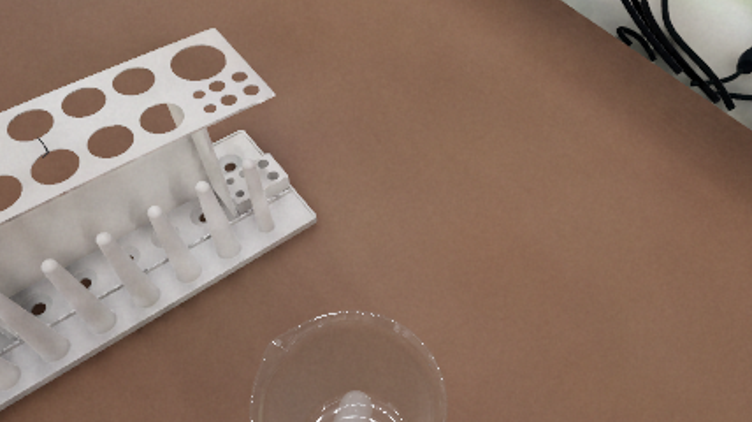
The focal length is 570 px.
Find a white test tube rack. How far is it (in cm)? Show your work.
Location: (20, 357)
Edge pixels: (29, 100), (156, 316)
Size in the image = √((156 - 29)² + (316 - 100)²) = 251 px
True size ≈ 13.8 cm
Distance from the camera = focal length × true size / size in the image = 570 × 13.8 / 251 = 31.3 cm
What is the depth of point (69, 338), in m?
0.34
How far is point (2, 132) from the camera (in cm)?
29.6
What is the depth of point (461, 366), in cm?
33.6
